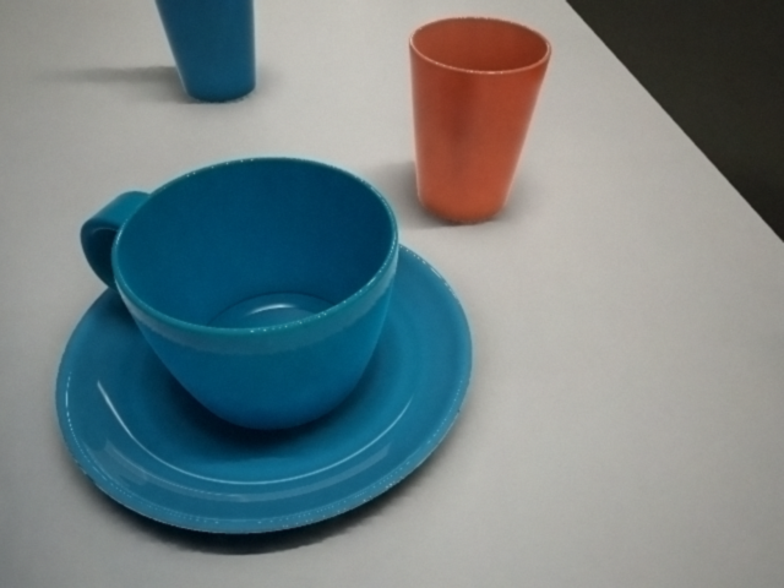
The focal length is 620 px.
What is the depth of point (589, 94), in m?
0.277
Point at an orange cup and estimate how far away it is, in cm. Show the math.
Position in the image: (459, 65)
Edge pixels: (480, 17), (480, 220)
Span in the image = 220 - 17 = 203 px
Physical span ≈ 6.3 cm
Depth = focal length · physical span / span in the image = 620 · 6.3 / 203 = 19.2 cm
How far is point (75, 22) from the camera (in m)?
0.326
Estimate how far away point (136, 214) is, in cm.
13.3
